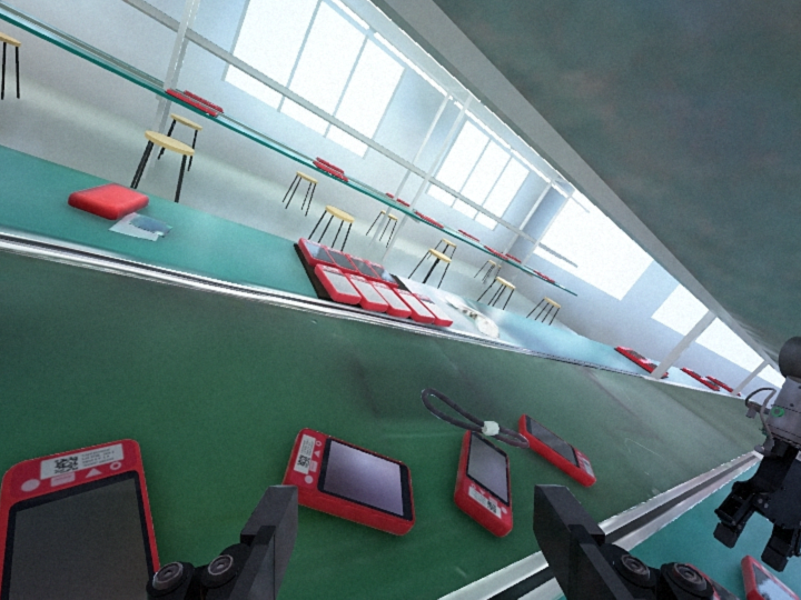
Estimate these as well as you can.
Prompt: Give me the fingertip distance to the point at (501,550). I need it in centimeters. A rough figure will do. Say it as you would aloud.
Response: Thirty-two centimetres

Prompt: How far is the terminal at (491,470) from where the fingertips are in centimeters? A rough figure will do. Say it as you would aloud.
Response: Thirty-five centimetres

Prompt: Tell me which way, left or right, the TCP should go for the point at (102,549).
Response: Left

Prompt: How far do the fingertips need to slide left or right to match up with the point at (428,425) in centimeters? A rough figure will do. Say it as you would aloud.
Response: Right: five centimetres

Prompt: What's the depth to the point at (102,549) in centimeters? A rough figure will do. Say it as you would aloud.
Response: Seventeen centimetres

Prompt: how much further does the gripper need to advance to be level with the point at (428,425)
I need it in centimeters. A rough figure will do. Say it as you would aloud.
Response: Thirty-four centimetres

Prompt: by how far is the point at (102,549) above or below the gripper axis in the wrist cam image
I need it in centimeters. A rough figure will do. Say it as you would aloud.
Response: Down: eight centimetres

